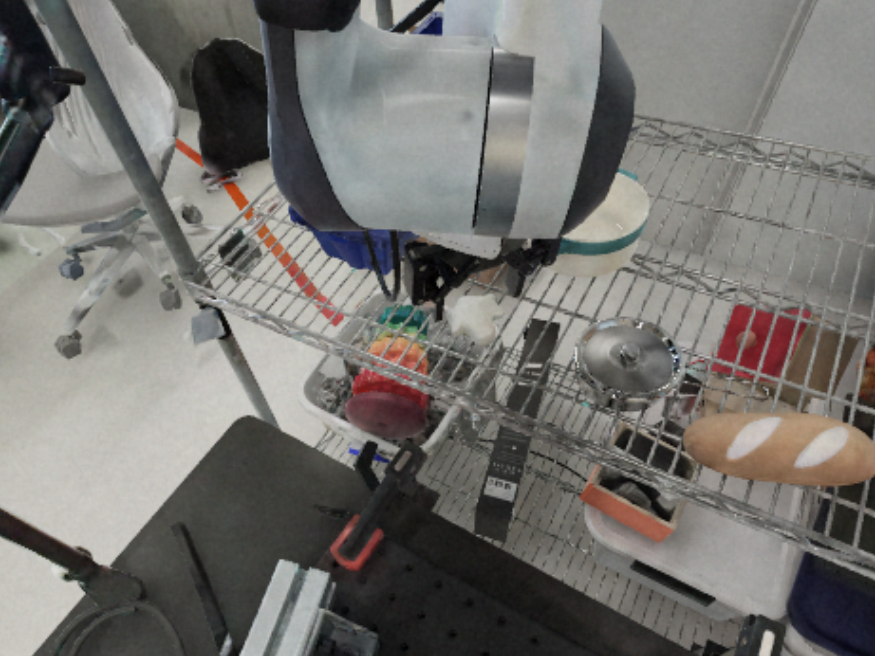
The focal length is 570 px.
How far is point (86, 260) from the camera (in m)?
1.907
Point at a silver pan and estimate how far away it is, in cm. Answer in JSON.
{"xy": [640, 346], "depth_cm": 54.7}
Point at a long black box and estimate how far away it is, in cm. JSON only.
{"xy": [503, 455], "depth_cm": 105.6}
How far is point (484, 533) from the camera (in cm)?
108.2
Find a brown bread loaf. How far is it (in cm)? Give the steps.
Position in the image: (758, 454)
Edge pixels: (781, 413), (781, 482)
Size in pixels = 482 - 413 = 69 px
Actual size: about 5.6 cm
Distance = focal length * actual size / size in pixels = 570 * 5.6 / 69 = 46.3 cm
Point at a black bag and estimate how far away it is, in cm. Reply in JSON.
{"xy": [230, 69], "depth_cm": 188.4}
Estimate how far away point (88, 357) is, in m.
1.655
